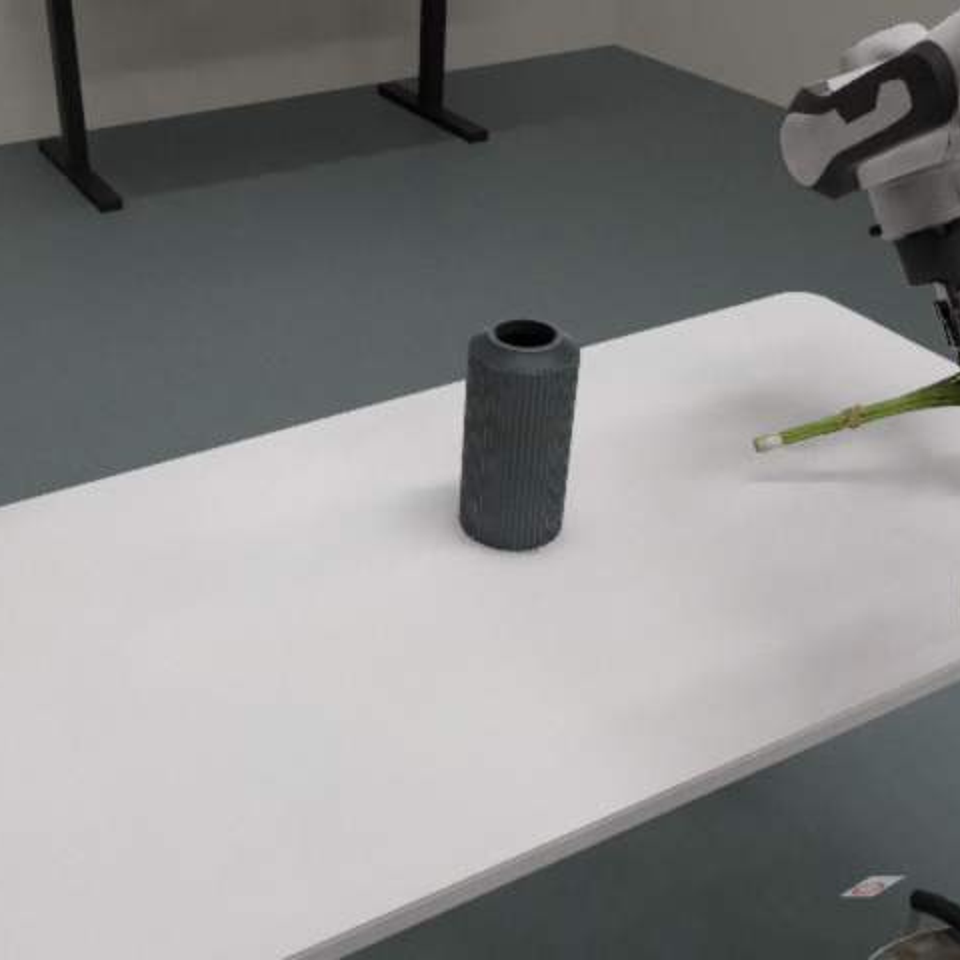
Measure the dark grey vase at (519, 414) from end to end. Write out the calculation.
Actual size ≈ 20.9 cm
Edge pixels: (512, 551), (525, 318)
Size in pixels = √((525 − 512)² + (551 − 318)²) = 233 px
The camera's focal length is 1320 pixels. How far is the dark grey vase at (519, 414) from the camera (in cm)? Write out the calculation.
Distance from the camera = focal length × actual size ÷ size in pixels = 1320 × 20.9 ÷ 233 = 118.4 cm
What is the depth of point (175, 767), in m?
0.97
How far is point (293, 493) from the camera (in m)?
1.28
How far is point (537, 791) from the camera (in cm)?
94.7
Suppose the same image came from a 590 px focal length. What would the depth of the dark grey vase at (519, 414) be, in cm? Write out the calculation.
Distance from the camera = focal length × actual size ÷ size in pixels = 590 × 20.9 ÷ 233 = 52.9 cm
